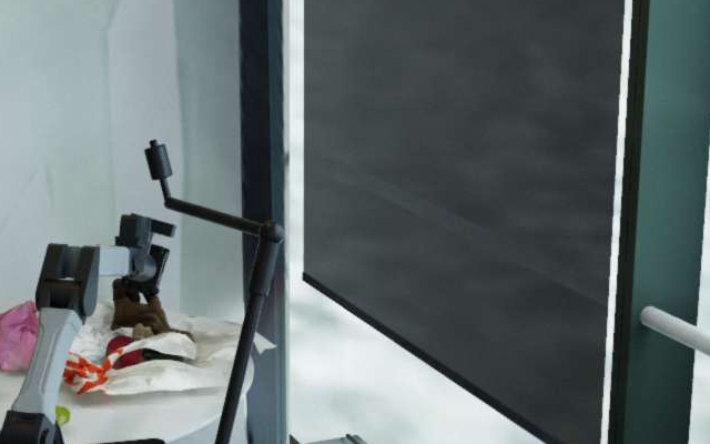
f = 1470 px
How far away does the spot at pixel (667, 131) sit from the point where this was shot?
=> 2.85 m
how far away is the spot at pixel (254, 387) from the camera in this shot
=> 4.35 m
Tell me the distance between the spot at pixel (158, 171) and the spot at pixel (668, 236).
=> 1.08 m
Judge whether the spot at pixel (104, 96) lies more than 5 m away from the camera.
=> no
Work out how far the spot at pixel (104, 96) is from the spot at pixel (132, 8).
=> 0.25 m
